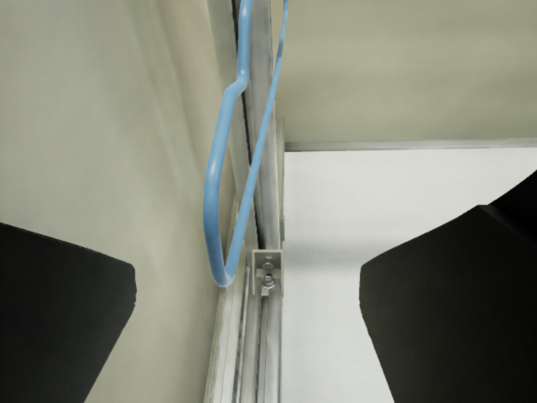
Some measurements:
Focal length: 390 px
* **pixel [226, 18] left/right of gripper:** left
* **pixel [155, 368] left/right of gripper:** left
* **pixel [108, 364] left/right of gripper:** left
* **left-right and up-down from the gripper axis to the light blue hanger at [224, 125] (centimetres; count left and down as positive):** +1, -3
* **Up/down to aim the fingers at pixel [108, 364] (camera frame):** down
* **gripper advance to level with pixel [108, 364] (centimetres):** 8
* **the light blue hanger at [224, 125] camera distance (centimetres):** 10
